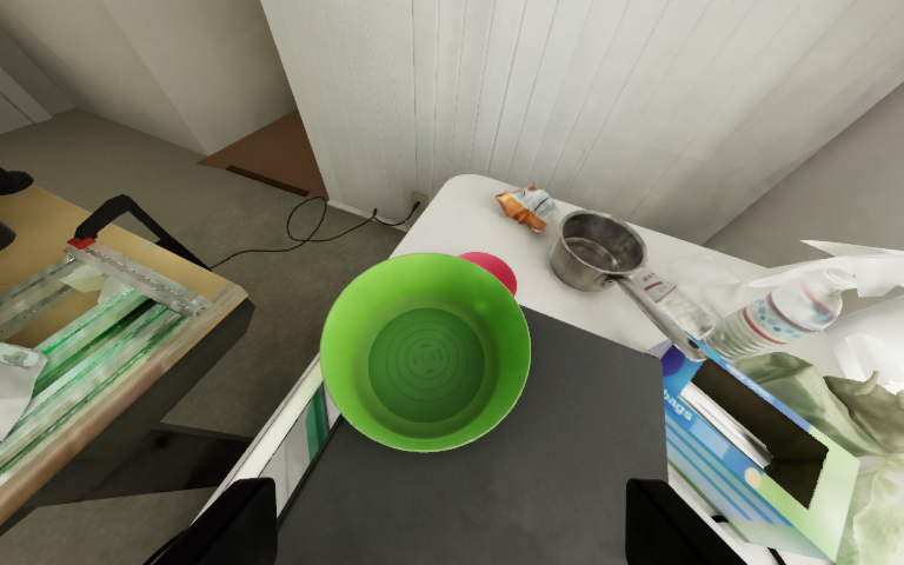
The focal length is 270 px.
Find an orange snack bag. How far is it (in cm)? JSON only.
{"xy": [523, 203], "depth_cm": 56.5}
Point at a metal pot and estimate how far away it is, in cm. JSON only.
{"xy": [613, 246], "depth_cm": 52.7}
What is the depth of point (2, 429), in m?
0.308
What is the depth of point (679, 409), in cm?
31.6
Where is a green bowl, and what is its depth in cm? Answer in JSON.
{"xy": [460, 353], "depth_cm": 19.7}
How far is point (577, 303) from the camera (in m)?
0.484
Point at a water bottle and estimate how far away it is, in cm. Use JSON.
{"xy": [782, 321], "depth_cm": 33.8}
